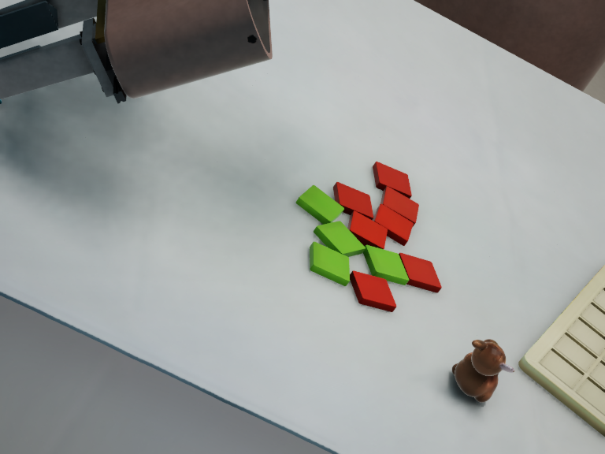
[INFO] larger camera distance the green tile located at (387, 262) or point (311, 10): point (311, 10)
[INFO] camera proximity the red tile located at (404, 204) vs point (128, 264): point (128, 264)
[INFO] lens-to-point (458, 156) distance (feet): 5
